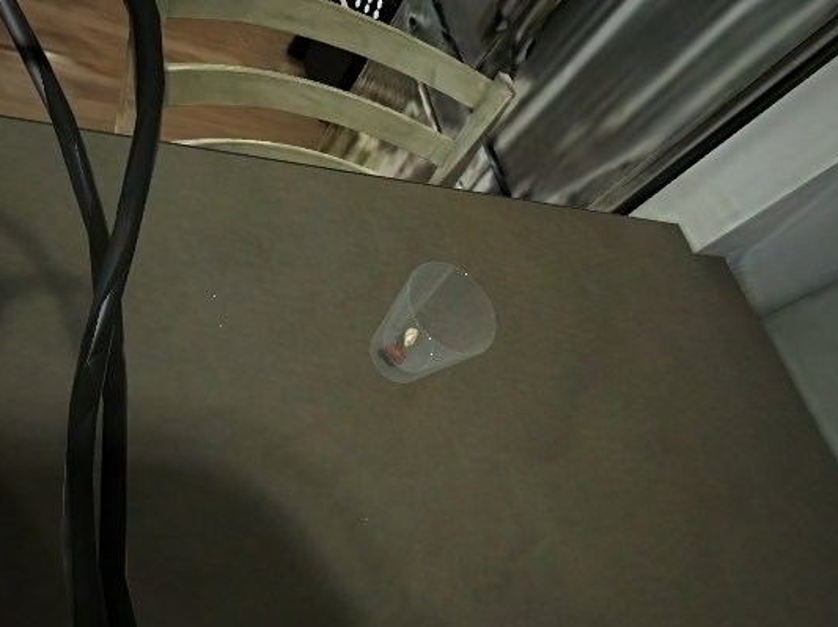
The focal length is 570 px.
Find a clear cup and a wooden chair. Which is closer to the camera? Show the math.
Clear cup: pixel (430, 341), depth ≈ 38.0 cm
Wooden chair: pixel (194, 91), depth ≈ 61.6 cm
Compare the depths: 38.0 < 61.6
Answer: clear cup
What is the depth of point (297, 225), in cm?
47.2
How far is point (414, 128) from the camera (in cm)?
78.9
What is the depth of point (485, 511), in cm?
44.1
